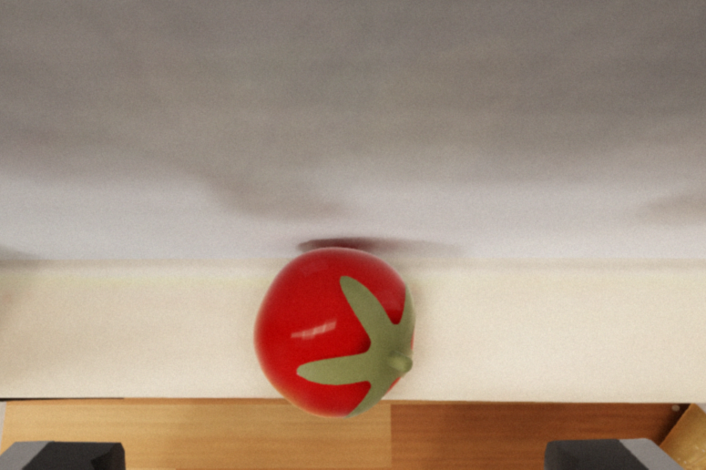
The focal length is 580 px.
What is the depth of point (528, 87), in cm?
6.0
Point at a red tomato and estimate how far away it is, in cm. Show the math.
Pixel: (340, 363)
Endpoints: (276, 390), (395, 270)
Size in the image = √((395 − 276)² + (390 − 270)²) = 169 px
True size ≈ 4.0 cm
Distance = focal length × true size / size in the image = 580 × 4.0 / 169 = 13.7 cm
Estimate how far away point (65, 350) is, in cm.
16.7
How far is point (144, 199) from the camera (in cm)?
10.4
